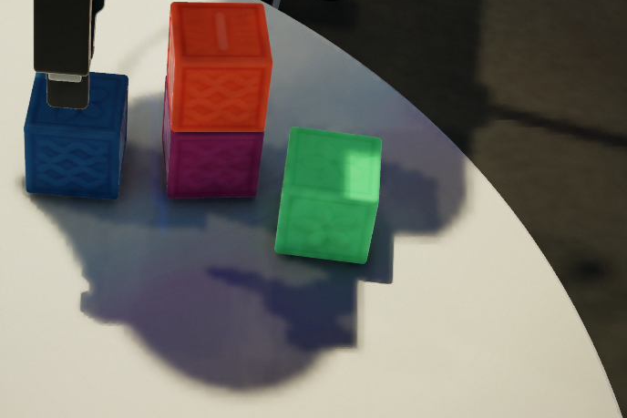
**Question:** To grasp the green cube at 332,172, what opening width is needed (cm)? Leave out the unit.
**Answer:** 5.5

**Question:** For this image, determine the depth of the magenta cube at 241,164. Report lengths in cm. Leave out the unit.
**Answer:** 85.2

